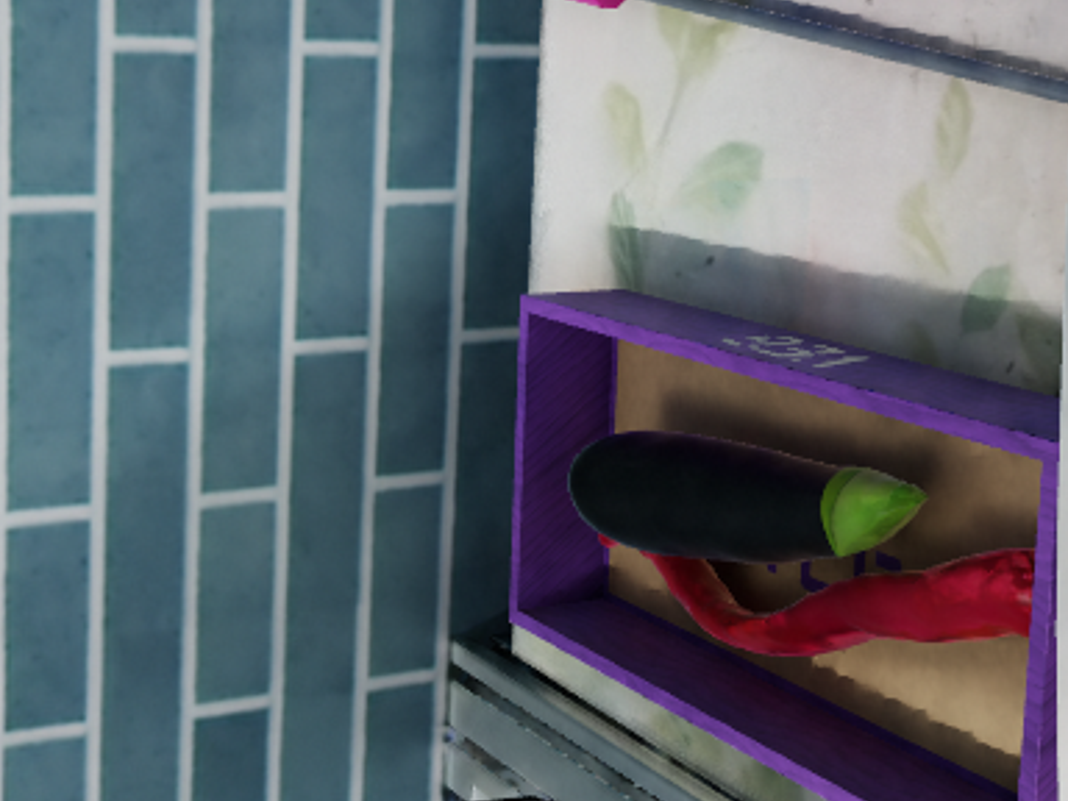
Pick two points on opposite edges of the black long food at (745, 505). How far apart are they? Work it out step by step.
Actual size ~ 3.8 cm
Endpoints: (737, 561), (754, 445)
Size in the image = sqrt((754 - 737)**2 + (561 - 445)**2) = 117 px
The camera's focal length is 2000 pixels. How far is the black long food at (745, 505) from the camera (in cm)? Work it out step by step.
Depth = focal length * actual size / size in the image = 2000 * 3.8 / 117 = 65.0 cm
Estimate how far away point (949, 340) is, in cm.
60.7
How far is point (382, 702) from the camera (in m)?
0.89
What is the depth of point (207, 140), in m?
0.80
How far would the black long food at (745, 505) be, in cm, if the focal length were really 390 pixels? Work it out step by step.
Depth = focal length * actual size / size in the image = 390 * 3.8 / 117 = 12.7 cm
